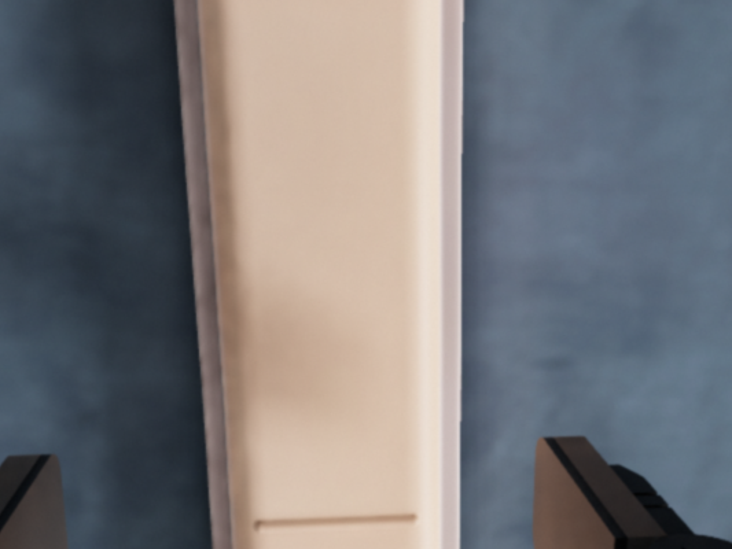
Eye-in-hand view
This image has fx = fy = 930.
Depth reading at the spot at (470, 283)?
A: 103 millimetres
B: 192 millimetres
B
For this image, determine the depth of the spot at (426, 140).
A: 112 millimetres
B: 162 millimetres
B
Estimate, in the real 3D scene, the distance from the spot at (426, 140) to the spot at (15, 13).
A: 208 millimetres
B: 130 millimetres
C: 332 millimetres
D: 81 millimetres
D
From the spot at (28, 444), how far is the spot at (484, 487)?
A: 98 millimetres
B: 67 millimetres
A
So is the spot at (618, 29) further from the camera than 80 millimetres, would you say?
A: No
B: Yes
B
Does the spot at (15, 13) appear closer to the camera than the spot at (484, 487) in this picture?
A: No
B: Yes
B
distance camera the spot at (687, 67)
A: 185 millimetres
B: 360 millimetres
A
